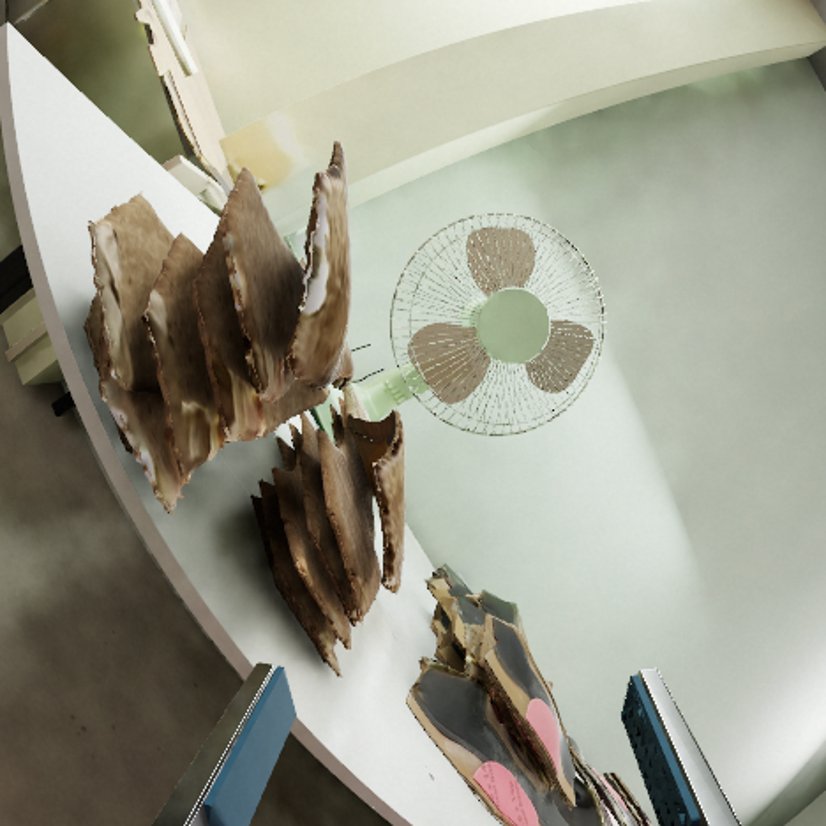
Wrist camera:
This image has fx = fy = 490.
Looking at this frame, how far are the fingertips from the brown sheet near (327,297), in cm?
Approximately 17.3 centimeters.
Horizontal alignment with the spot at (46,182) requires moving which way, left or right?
Left for the spot at (46,182).
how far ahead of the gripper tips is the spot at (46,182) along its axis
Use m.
Looks like 0.121 meters.
